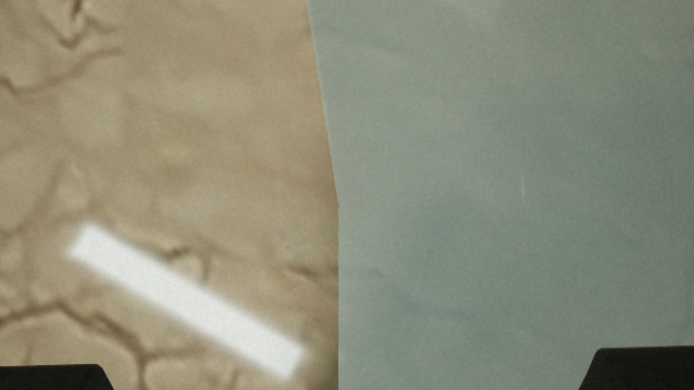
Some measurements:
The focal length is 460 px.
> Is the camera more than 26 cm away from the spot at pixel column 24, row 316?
No
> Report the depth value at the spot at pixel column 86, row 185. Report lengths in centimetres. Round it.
Roughly 17 cm
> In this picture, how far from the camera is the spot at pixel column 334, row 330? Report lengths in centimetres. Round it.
Roughly 17 cm
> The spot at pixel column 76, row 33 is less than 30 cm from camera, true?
Yes
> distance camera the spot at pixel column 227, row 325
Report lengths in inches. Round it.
Roughly 7 in
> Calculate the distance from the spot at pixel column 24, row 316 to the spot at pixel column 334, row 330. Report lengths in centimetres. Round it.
Roughly 11 cm
